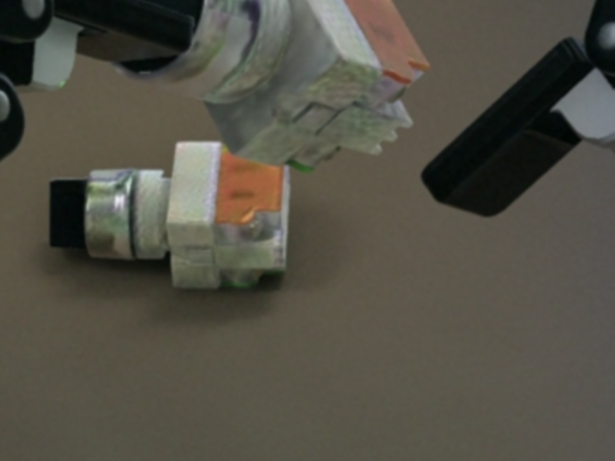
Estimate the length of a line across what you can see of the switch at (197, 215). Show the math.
Real span ~ 7.6 cm
Endpoints: (49, 215), (287, 215)
Span in the image = 287 - 49 = 238 px
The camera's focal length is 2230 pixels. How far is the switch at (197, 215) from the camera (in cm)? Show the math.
Distance = focal length * real span / span in the image = 2230 * 7.6 / 238 = 71.2 cm
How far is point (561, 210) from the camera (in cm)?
71.9
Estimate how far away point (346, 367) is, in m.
0.674
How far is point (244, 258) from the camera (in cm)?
68.7
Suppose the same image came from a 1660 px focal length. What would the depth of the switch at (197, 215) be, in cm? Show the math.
Distance = focal length * real span / span in the image = 1660 * 7.6 / 238 = 53.0 cm
